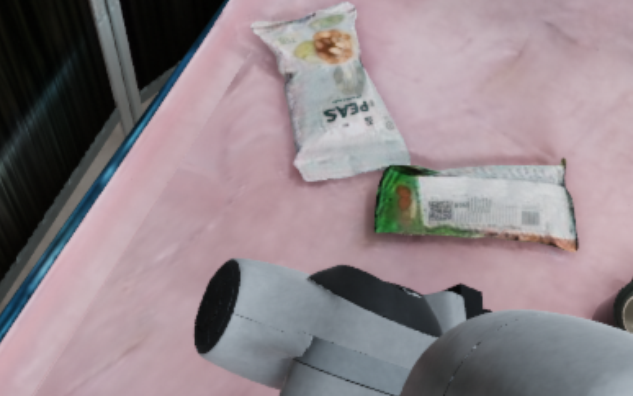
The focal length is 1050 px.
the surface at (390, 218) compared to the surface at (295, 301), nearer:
The surface at (295, 301)
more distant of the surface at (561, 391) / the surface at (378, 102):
The surface at (378, 102)
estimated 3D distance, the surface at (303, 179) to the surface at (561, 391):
70.5 centimeters
